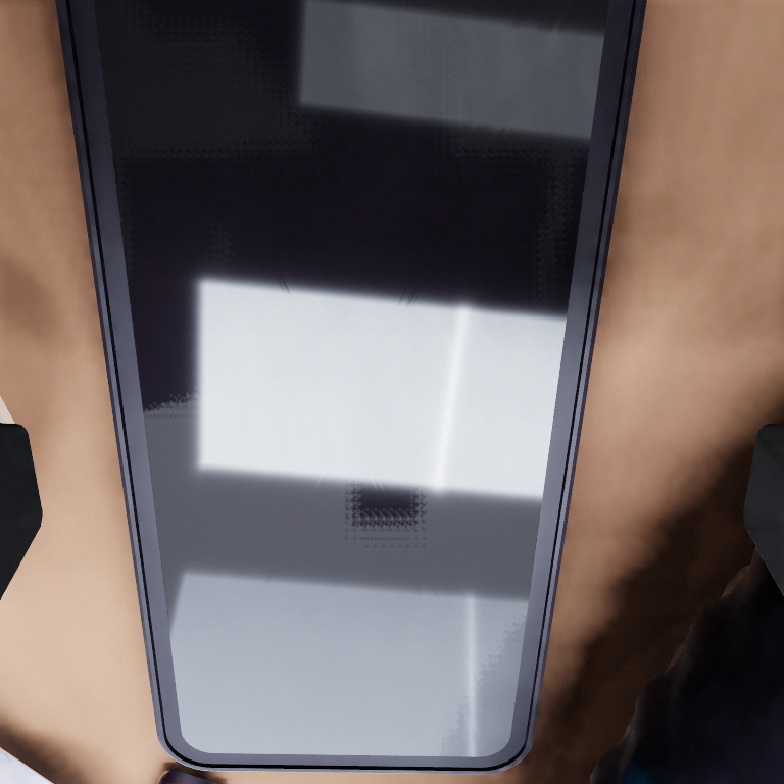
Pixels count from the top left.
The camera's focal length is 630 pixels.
Question: To line the hand up with pixel <487, 388>, how far left or right, and how far up or down?
Answer: 1.5 cm to the right and 0.6 cm up

Question: Is pixel <349, 253> inside 7 cm of the manipulator's finger tips?
Answer: yep

Question: The black smartphone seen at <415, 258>: still ahead of the fingertips after they advance 4 cm in the direction they face?
Answer: nope

Question: By how much should the gripper move forward to bring its tips level with pixel <495, 499>?
Answer: 2.0 cm

Question: In which direction and by how much should the end effector translate sideways to align with the black smartphone?
Answer: 0.3 cm to the right

Question: From the wrist camera view, is pixel <495, 499> on the gripper's left side?
Answer: nope

Question: Compute the up-down displacement of the black smartphone from the gripper's pointing axis in the gripper's frame.
Answer: 2.6 cm up

